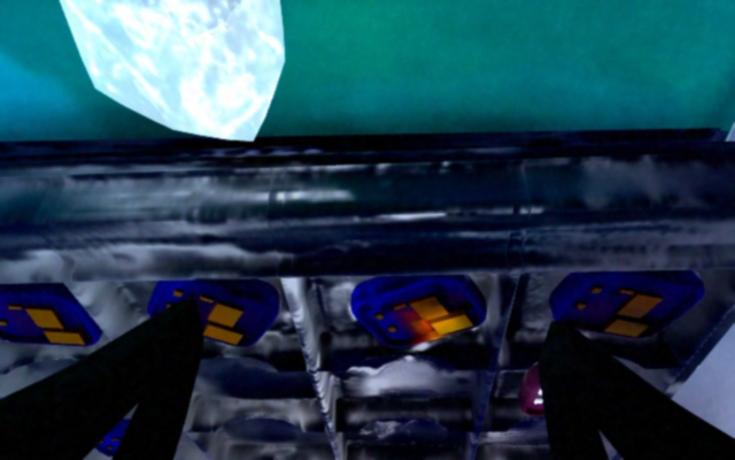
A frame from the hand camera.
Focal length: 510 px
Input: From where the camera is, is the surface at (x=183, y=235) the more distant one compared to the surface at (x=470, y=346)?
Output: nope
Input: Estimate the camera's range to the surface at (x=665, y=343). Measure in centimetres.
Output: approximately 18.8 cm
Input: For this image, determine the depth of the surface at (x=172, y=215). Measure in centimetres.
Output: approximately 14.2 cm
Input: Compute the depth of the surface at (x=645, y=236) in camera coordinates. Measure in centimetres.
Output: approximately 14.2 cm
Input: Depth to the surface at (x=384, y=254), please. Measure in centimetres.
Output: approximately 15.0 cm
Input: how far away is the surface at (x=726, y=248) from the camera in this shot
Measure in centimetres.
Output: approximately 14.4 cm
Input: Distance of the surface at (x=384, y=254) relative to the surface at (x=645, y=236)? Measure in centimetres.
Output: approximately 7.4 cm
